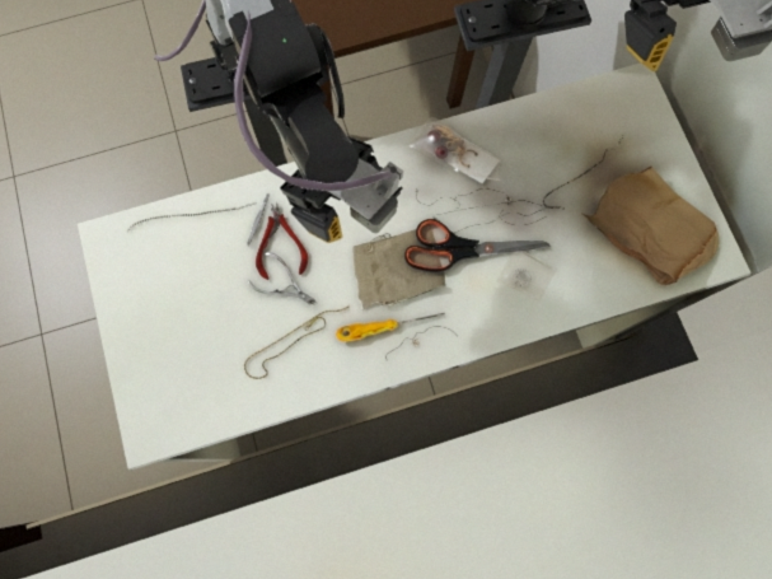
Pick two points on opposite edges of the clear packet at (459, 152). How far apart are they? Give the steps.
Physical size: about 14.2 cm
Endpoints: (418, 129), (498, 175)
Size in pixels = sqrt((498 - 418)^2 + (175 - 129)^2) = 92 px
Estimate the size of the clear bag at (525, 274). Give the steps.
Physical size: about 6.7 cm
Endpoints: (506, 264), (547, 285)
Size in pixels = sqrt((547 - 506)^2 + (285 - 264)^2) = 46 px
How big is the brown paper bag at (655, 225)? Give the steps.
Physical size: about 17.6 cm
Endpoints: (609, 185), (701, 265)
Size in pixels = sqrt((701 - 609)^2 + (265 - 185)^2) = 122 px
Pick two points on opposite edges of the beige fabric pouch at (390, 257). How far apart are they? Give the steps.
Physical size: about 10.7 cm
Endpoints: (383, 234), (405, 300)
Size in pixels = sqrt((405 - 383)^2 + (300 - 234)^2) = 70 px
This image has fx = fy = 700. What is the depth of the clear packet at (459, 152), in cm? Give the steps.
Distance from the camera = focal length * physical size / size in pixels = 700 * 14.2 / 92 = 108.0 cm
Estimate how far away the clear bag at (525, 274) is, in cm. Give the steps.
Distance from the camera = focal length * physical size / size in pixels = 700 * 6.7 / 46 = 102.0 cm
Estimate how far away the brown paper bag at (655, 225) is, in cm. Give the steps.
Distance from the camera = focal length * physical size / size in pixels = 700 * 17.6 / 122 = 101.0 cm
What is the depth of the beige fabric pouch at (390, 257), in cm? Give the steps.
Distance from the camera = focal length * physical size / size in pixels = 700 * 10.7 / 70 = 107.0 cm
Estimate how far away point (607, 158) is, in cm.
109.2
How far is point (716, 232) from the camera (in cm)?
104.9
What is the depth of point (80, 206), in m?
1.874
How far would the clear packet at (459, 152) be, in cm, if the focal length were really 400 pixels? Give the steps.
Distance from the camera = focal length * physical size / size in pixels = 400 * 14.2 / 92 = 61.7 cm
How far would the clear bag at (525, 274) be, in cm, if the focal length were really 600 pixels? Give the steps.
Distance from the camera = focal length * physical size / size in pixels = 600 * 6.7 / 46 = 87.4 cm
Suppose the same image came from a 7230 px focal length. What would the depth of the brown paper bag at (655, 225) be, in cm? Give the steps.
Distance from the camera = focal length * physical size / size in pixels = 7230 * 17.6 / 122 = 1043.0 cm
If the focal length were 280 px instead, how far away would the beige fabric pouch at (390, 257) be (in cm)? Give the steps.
Distance from the camera = focal length * physical size / size in pixels = 280 * 10.7 / 70 = 42.8 cm
